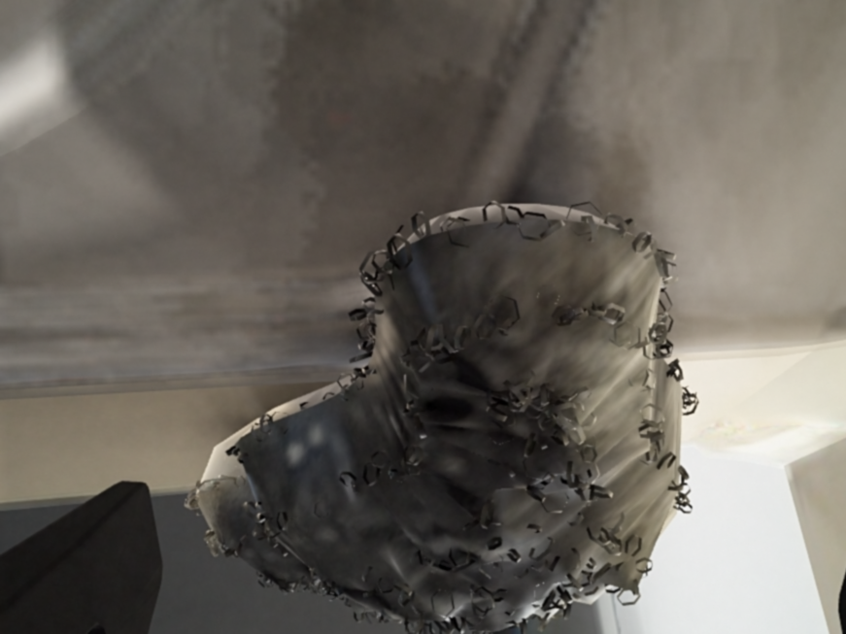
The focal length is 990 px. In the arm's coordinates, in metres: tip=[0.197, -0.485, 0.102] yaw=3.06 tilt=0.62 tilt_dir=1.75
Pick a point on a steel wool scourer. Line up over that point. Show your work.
Steel wool scourer: at (369, 491)
Where the gripper would land: (485, 426)
Gap right in the image ~ -0.016 m
Gap up in the image ~ -0.024 m
Image right, in the arm's axes = (cos(yaw), sin(yaw)) = (cos(3.06), sin(3.06)) = (-0.997, 0.082)
Image up, in the arm's axes = (-sin(yaw), cos(yaw)) = (-0.082, -0.997)
Move = gap right * image right + gap up * image up = -0.016 * (-0.997, 0.082) + (-0.024) * (-0.082, -0.997) = (0.018, 0.023) m
Target = tip + move = (0.197, -0.485) + (0.018, 0.023) = (0.215, -0.462) m
Distance to move = sqrt(0.018**2 + 0.023**2) = 0.029 m
Lined up before moving (within 0.02 m)? 0.029 >= 0.02, so no
